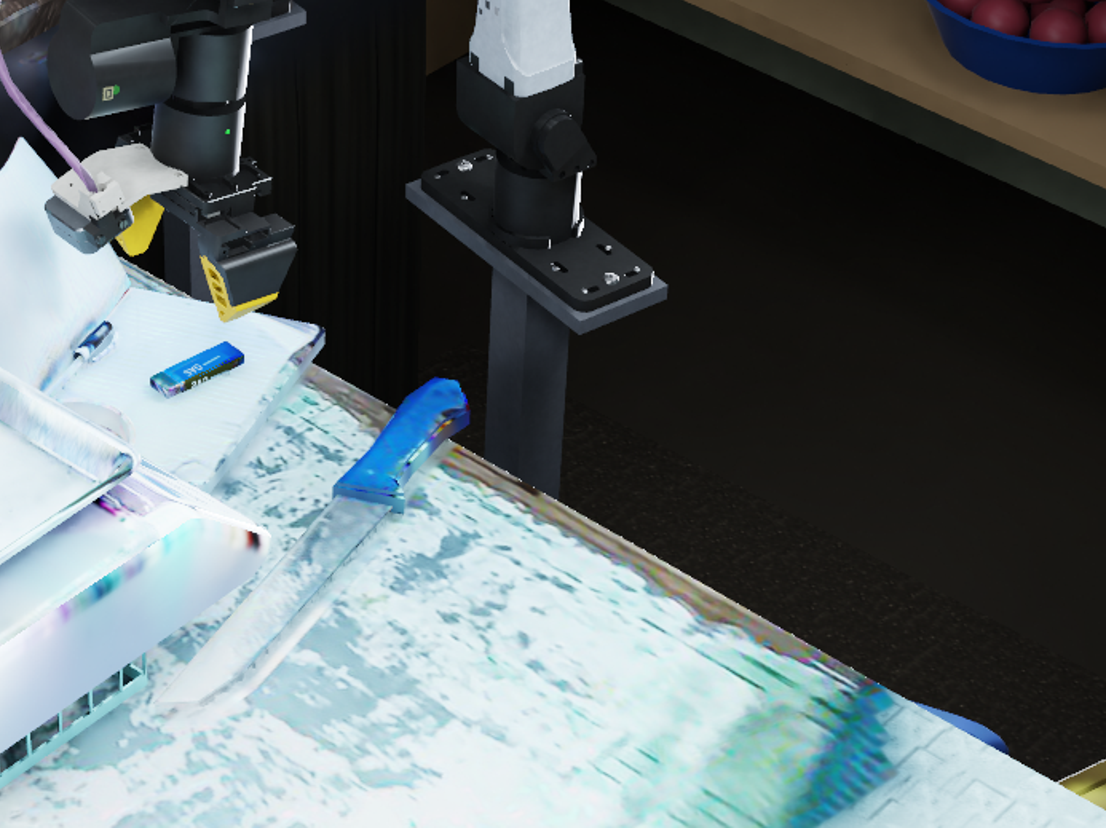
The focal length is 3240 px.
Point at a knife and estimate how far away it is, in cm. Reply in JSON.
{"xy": [387, 461], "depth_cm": 213.3}
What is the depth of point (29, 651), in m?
1.75
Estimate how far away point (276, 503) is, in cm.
211.8
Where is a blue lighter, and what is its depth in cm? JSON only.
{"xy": [190, 369], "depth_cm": 218.7}
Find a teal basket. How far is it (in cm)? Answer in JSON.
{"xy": [24, 766], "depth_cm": 189.6}
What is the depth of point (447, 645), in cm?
201.8
